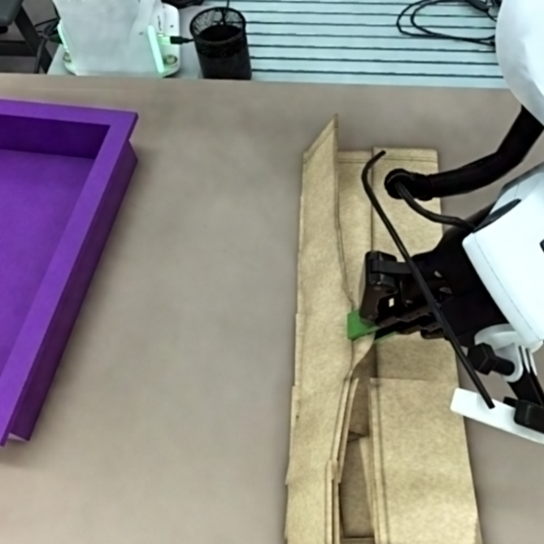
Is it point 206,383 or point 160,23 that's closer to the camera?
point 206,383
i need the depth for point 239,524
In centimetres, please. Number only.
47.6
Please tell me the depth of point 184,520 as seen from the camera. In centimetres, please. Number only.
48.2
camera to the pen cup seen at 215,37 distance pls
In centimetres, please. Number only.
88.3
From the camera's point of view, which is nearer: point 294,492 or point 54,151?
point 294,492
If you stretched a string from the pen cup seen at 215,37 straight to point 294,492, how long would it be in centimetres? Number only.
70.3
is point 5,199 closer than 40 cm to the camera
no
